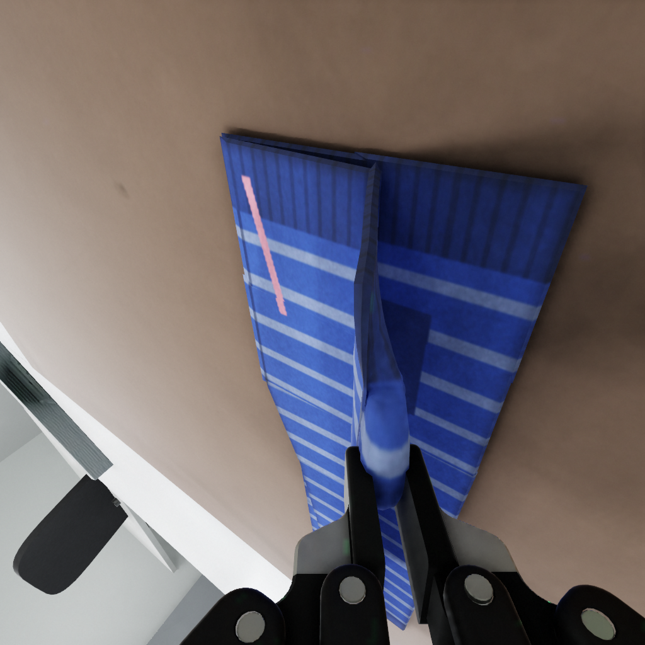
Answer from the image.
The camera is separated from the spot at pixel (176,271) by 0.279 m.
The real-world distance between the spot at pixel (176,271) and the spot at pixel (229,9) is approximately 0.169 m.
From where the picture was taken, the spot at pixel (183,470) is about 0.610 m away.
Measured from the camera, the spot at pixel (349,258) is 0.166 m away.
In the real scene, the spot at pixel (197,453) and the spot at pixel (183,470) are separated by 0.129 m, point to point.
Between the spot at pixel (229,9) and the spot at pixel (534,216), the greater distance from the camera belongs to the spot at pixel (229,9).
